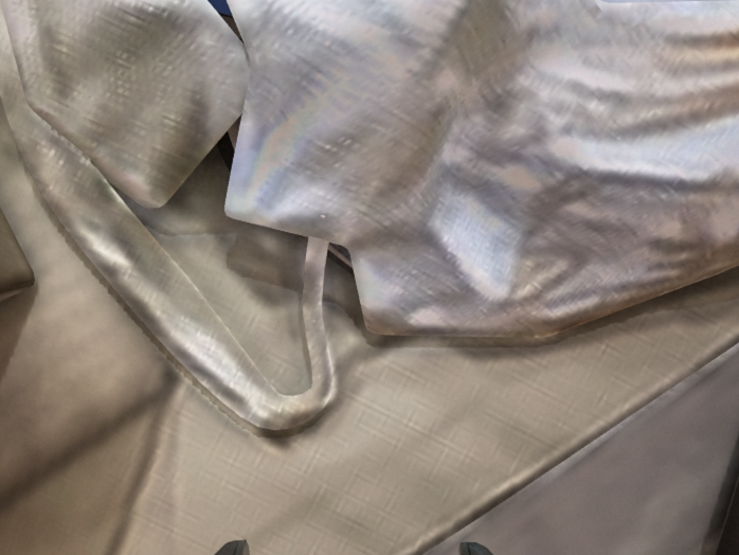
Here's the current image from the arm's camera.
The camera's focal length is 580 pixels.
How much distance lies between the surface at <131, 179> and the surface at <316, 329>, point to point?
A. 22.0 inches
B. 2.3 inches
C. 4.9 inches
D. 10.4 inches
B
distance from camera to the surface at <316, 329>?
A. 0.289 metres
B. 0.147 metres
B
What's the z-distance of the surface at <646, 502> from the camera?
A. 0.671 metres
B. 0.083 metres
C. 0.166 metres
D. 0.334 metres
C
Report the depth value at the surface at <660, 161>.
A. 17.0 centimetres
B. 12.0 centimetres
B
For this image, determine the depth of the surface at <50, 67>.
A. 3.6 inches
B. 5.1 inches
B
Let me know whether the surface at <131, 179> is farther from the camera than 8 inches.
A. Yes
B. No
B
